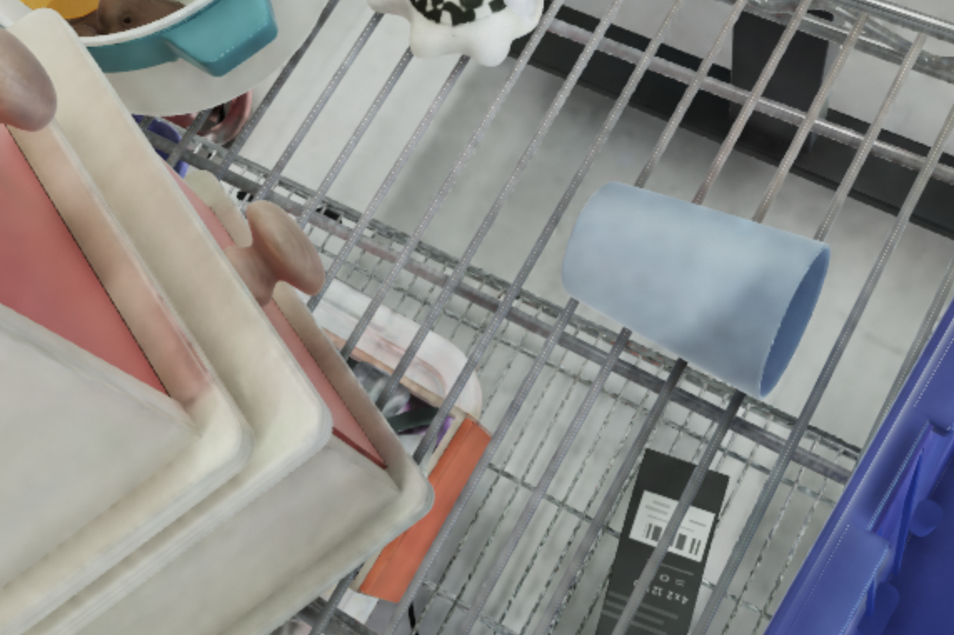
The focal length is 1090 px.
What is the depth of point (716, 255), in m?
0.303
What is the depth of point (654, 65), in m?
0.384
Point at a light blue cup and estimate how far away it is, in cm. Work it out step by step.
Position in the image: (619, 252)
Edges: (579, 215), (806, 328)
Span in pixels = √((806 - 579)² + (328 - 215)²) = 254 px
Physical span ≈ 7.9 cm
Depth = focal length · physical span / span in pixels = 1090 · 7.9 / 254 = 33.9 cm
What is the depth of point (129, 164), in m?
0.272
